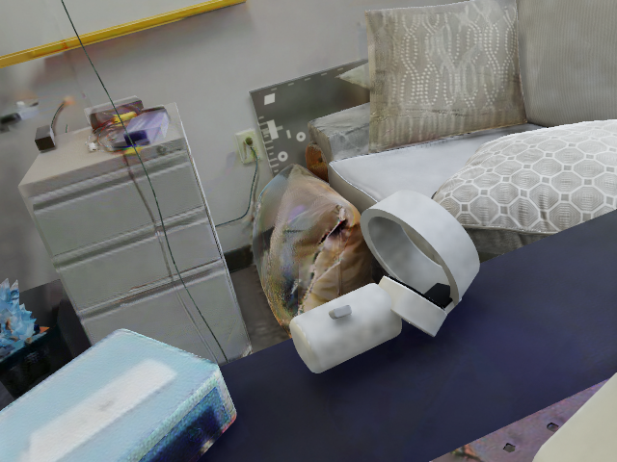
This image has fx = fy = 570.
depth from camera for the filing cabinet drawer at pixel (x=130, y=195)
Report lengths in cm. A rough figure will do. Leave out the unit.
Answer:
137
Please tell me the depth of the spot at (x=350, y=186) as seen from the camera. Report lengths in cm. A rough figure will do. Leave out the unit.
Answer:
156
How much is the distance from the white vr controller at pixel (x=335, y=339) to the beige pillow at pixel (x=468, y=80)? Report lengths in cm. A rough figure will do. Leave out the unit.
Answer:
143
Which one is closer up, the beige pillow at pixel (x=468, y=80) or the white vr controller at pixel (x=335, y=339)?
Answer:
white vr controller
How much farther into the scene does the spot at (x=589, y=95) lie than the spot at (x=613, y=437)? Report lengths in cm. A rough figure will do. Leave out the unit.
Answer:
131
